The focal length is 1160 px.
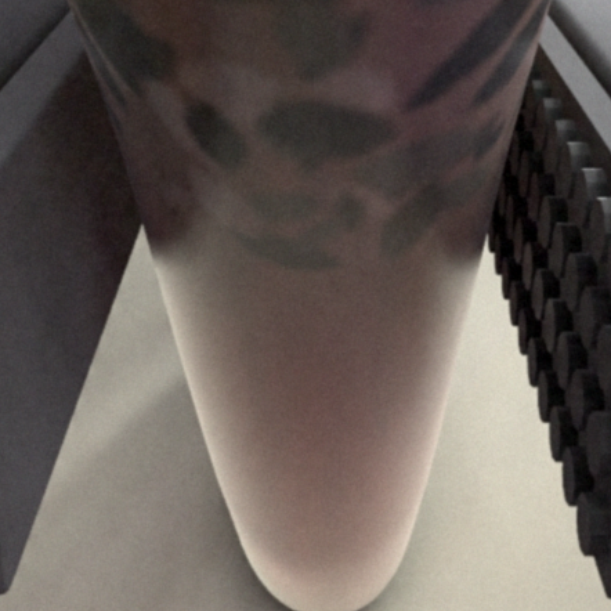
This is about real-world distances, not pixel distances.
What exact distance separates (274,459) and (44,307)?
3.7 centimetres

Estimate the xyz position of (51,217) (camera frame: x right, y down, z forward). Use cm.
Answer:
(-1.4, -0.5, 6.6)

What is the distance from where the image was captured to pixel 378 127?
0.053m

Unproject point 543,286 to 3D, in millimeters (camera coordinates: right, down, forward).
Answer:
(14, -1, 69)

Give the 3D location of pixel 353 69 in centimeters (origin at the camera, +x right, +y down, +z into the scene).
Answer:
(0.2, -1.0, 4.9)

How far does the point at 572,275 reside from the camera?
61mm

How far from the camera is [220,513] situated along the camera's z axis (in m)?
0.171

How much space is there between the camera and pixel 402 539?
140 mm

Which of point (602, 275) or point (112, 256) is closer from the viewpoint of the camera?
point (602, 275)

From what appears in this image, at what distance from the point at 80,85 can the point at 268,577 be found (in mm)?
89

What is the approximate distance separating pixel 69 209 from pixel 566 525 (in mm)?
118

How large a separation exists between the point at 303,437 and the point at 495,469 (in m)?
0.089

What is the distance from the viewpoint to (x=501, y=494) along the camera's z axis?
0.172 metres

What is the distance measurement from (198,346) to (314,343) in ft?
0.047

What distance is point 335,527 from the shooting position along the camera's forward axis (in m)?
0.114

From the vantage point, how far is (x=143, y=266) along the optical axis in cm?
19.1

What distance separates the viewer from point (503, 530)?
0.555ft

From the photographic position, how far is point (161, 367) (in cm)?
18.2
